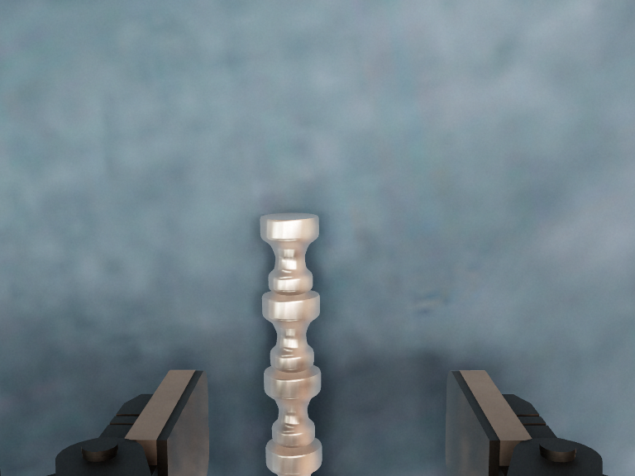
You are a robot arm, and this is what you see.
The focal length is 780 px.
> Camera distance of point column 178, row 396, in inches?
5.4 inches
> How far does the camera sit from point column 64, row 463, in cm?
10.7 centimeters
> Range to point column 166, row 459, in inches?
4.6 inches
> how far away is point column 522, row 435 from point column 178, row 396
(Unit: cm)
5.8 centimeters
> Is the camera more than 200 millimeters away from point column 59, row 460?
No
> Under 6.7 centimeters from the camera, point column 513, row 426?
No
